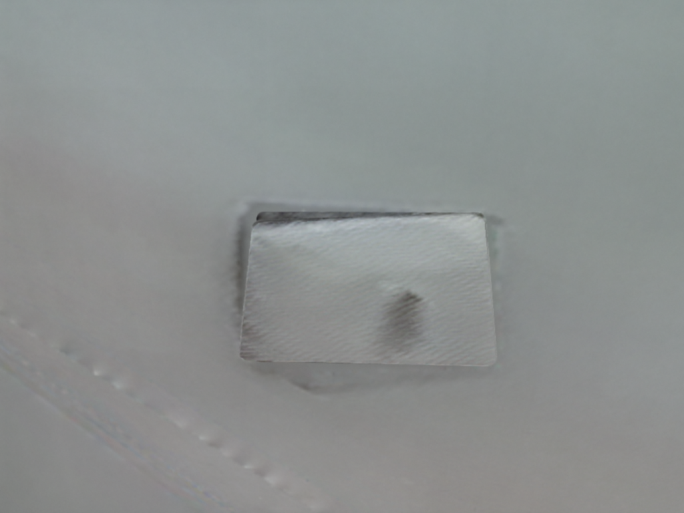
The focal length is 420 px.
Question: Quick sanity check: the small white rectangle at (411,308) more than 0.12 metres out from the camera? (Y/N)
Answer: Y

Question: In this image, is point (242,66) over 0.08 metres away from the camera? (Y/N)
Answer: Y

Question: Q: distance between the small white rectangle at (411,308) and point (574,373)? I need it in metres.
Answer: roughly 0.090 metres

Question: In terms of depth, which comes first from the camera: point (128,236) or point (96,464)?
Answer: point (128,236)

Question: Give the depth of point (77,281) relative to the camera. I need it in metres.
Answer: roughly 0.208 metres

